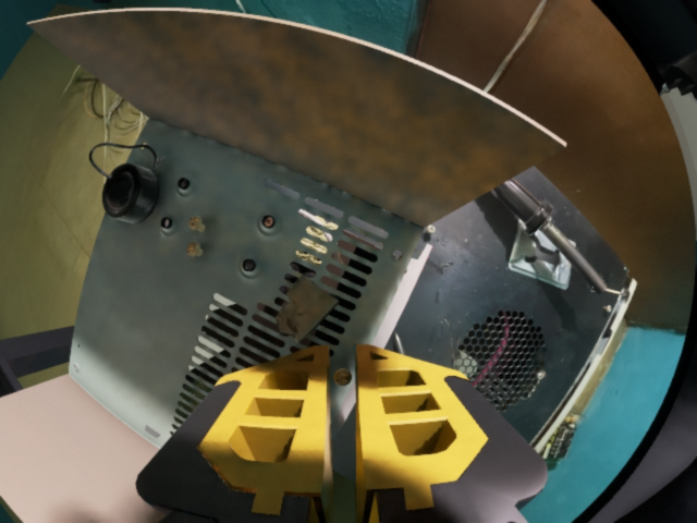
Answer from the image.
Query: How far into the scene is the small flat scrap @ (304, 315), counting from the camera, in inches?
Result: 4.4 in
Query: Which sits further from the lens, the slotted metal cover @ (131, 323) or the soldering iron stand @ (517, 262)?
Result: The soldering iron stand
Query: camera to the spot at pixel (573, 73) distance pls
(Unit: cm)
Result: 23.8 cm
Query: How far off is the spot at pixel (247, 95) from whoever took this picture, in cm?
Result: 6.0 cm
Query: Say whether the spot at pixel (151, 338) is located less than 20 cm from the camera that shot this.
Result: Yes
